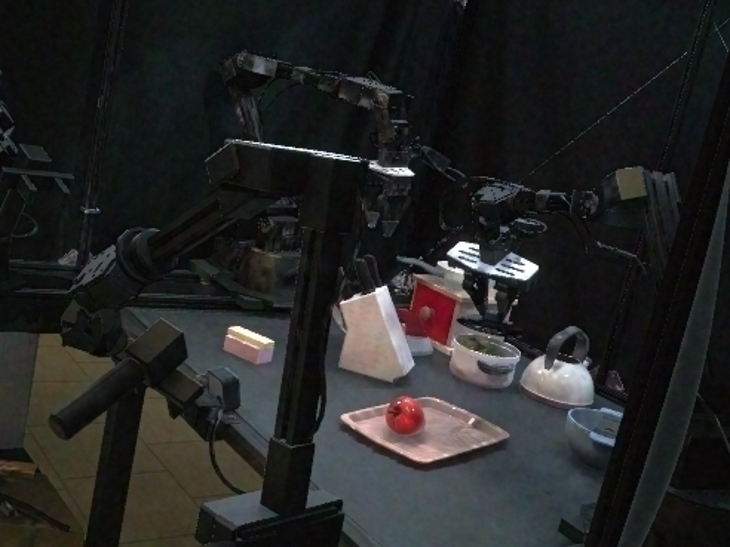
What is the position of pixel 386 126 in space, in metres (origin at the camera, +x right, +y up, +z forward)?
(0.036, 0.248, 1.524)

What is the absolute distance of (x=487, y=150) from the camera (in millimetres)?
1887

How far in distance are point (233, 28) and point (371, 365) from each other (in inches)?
28.07

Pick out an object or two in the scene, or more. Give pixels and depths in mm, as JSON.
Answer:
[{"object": "white kettle", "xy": [545, 378], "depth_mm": 1469}, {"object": "two-tone rectangular block", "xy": [236, 340], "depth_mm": 1373}, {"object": "white knife block", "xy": [379, 341], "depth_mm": 1393}, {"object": "white pot", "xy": [475, 362], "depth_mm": 1475}, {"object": "pale pinkish rectangular slab", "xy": [438, 443], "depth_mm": 1193}]

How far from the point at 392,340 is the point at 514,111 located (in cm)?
67.0

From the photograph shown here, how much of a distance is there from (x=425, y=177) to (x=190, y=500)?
114.9 cm

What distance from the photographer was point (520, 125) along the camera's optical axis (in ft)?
5.954

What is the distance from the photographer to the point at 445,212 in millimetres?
1982

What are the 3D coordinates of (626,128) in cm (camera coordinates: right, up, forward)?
(46.5, 25.8, 160.4)

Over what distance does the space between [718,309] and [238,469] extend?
169.6 centimetres

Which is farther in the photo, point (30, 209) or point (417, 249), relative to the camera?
point (417, 249)

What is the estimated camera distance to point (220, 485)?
8.568 feet

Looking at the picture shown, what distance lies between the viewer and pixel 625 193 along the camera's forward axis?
1.038m

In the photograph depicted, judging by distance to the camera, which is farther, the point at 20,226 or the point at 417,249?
the point at 417,249

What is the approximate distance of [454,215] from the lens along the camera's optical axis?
6.423ft

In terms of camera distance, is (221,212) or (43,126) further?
(43,126)

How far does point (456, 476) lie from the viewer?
110.8cm

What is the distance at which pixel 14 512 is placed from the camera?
158.4 cm
